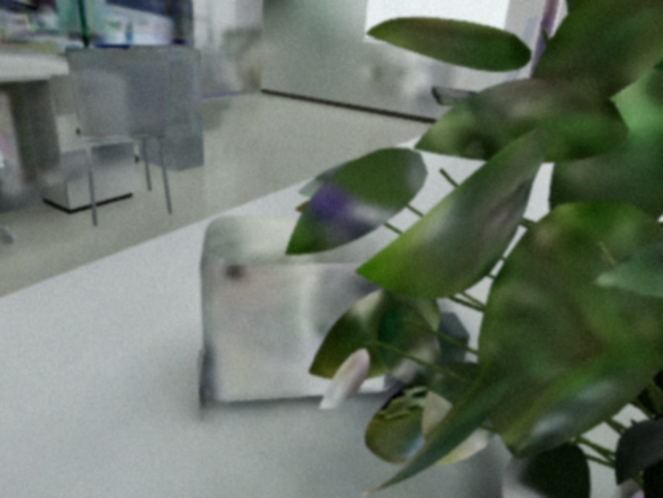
The range from the camera to the point at (491, 144) is 14.1cm.
Measured in 3D, the distance from the point at (491, 144) to the point at (255, 452) is 30.6cm.
From where the picture was taken, the point at (319, 221) is about 16.7cm away.
